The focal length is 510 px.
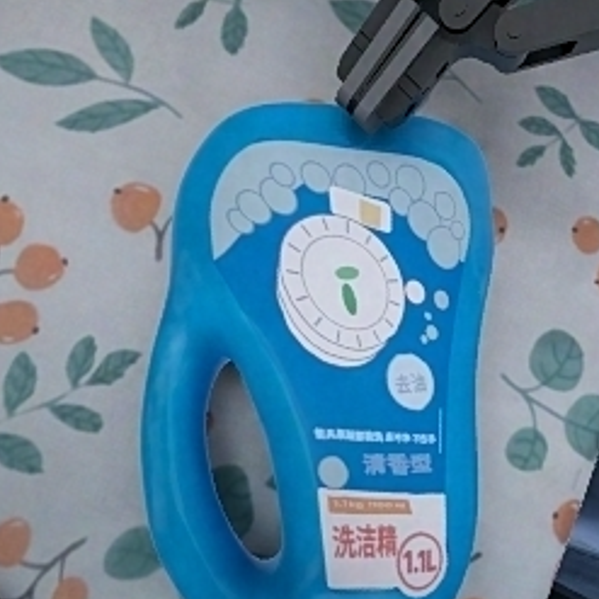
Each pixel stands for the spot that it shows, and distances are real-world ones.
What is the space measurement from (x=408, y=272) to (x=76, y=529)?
182 mm

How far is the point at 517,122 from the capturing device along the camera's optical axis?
29.2cm

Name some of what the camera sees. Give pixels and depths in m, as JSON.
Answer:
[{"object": "blue pump bottle", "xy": [372, 335], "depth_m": 0.188}]

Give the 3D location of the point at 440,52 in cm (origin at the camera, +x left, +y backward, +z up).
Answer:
(-4.8, -17.8, 7.8)

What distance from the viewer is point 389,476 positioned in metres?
0.173

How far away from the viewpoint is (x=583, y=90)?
29.9 centimetres

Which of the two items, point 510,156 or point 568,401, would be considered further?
point 510,156

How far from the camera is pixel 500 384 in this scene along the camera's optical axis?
249 millimetres

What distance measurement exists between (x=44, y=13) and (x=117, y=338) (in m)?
0.167

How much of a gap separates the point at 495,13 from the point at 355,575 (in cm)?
18.9

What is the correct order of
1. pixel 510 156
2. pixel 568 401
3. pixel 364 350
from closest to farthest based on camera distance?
pixel 364 350 → pixel 568 401 → pixel 510 156

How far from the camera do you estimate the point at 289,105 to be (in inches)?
8.47

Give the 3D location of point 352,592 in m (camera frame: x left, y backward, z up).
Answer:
(-0.019, -0.161, -0.102)

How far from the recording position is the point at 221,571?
176 mm

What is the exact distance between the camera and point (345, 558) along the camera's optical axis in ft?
0.535

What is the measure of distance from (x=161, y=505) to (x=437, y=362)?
0.115m

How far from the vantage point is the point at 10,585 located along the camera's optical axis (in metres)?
0.220
